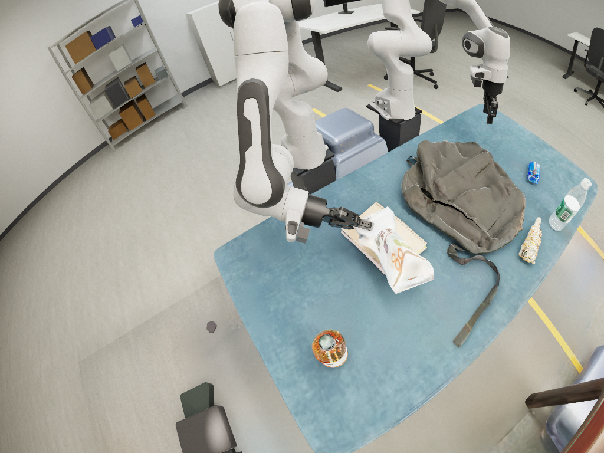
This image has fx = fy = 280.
The 3D distance between the tea bottle at (341, 351) and the white snack bag at (413, 269) comes to 26.2 cm.
The 3D distance between the clear water bottle at (555, 219) and the surface at (576, 333) comes to 105.8 cm.
The 3D distance between the backpack at (489, 214) and the surface at (272, 409) comes to 127.6 cm.
The 3D distance between the surface at (148, 328) and the surface at (157, 347) comes to 15.9 cm.
The 3D distance between the surface at (554, 368) and the surface at (215, 382) comes to 186.4 cm.
Between the white snack bag at (413, 269) and the backpack at (489, 214), the one more in the foreground is the white snack bag.
